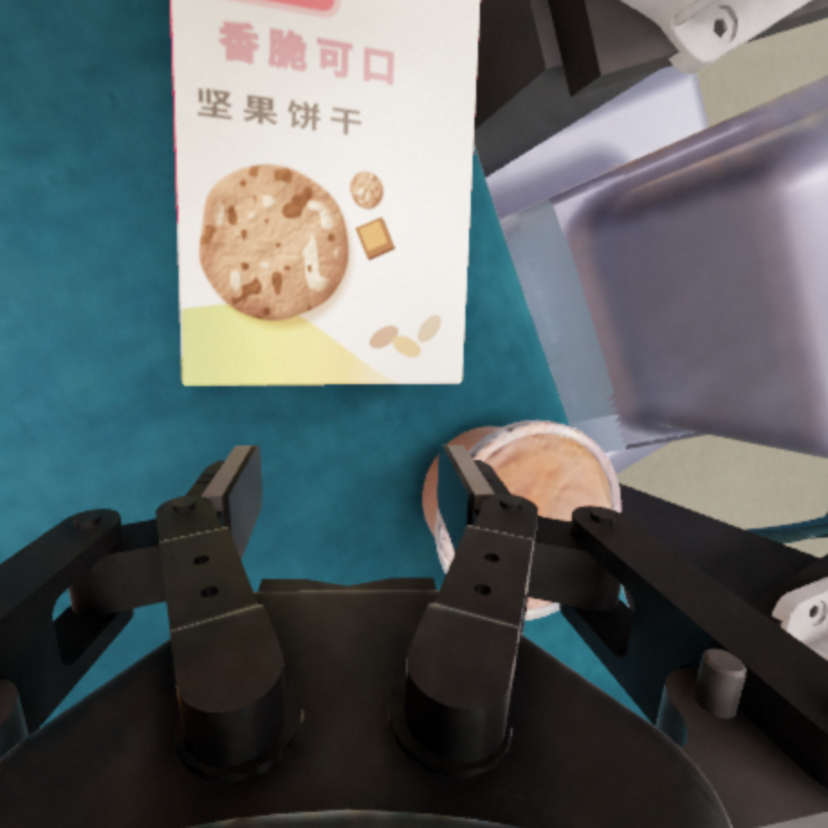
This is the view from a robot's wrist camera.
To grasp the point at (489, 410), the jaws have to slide right.
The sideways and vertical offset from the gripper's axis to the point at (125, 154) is 87 millimetres left and 106 millimetres up.
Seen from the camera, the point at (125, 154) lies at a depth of 188 millimetres.
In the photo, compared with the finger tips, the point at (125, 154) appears higher.
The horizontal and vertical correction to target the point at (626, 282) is 220 millimetres right and 51 millimetres up.
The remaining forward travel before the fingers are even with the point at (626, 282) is 249 millimetres.
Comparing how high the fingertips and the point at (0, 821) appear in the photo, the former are higher.
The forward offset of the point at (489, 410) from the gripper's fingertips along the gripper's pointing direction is 94 millimetres.
